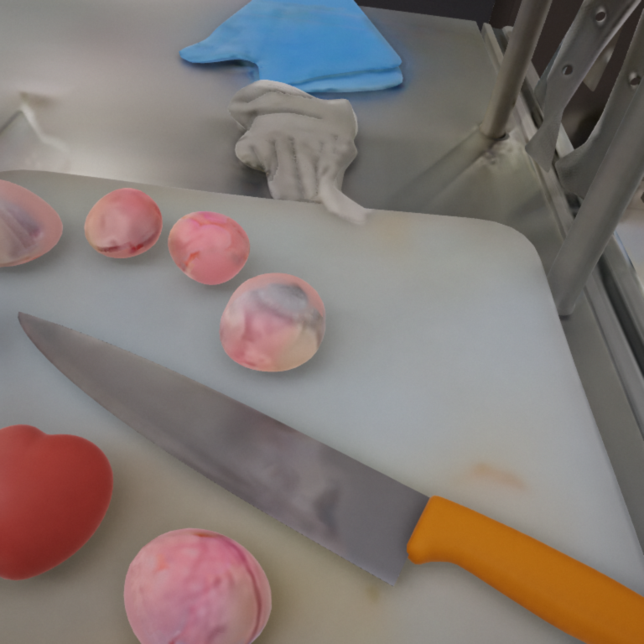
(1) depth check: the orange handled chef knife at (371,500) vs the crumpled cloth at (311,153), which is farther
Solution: The crumpled cloth
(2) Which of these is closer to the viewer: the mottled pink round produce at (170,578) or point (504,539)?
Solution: The mottled pink round produce at (170,578)
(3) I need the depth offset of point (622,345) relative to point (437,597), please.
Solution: 16.7 cm
